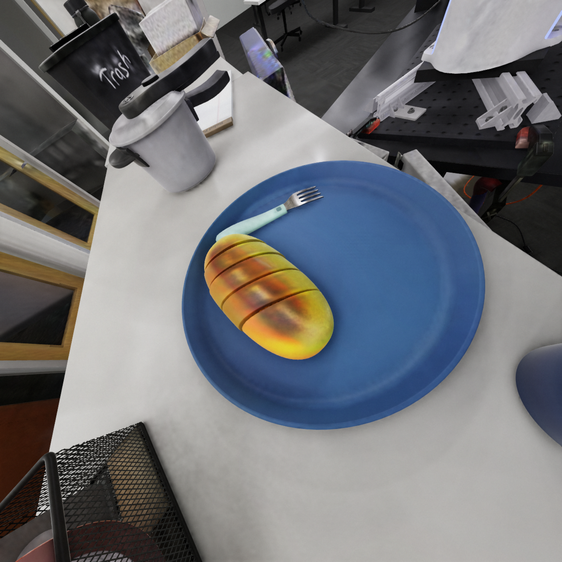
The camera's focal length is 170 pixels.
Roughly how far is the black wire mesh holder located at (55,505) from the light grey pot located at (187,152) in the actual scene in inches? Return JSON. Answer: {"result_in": 14.0}
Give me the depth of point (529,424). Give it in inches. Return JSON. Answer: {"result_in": 3.7}
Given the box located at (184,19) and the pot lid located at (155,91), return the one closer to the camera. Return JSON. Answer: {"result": "pot lid"}
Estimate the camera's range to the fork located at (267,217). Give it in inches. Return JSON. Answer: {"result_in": 8.0}
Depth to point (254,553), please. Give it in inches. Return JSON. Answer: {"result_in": 4.2}
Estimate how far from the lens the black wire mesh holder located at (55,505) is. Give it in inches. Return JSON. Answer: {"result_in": 3.7}
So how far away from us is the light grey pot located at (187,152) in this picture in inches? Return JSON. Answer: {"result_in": 10.2}
